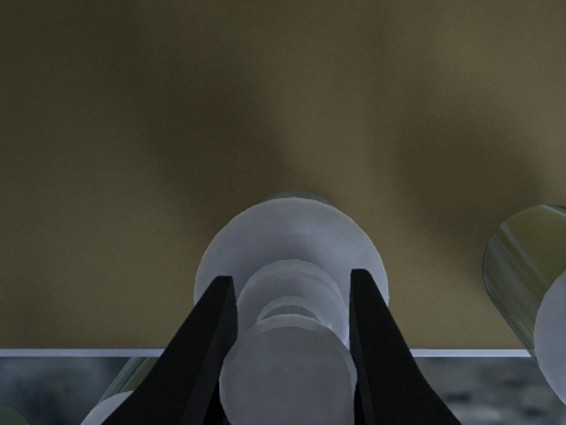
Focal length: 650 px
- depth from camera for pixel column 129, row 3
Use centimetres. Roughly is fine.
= 25
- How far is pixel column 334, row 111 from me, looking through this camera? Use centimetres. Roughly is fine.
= 26
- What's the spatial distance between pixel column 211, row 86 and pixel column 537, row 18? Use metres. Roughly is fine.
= 0.13
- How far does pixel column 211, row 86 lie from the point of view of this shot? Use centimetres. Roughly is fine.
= 26
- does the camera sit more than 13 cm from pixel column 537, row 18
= Yes
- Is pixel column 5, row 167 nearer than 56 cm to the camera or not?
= Yes
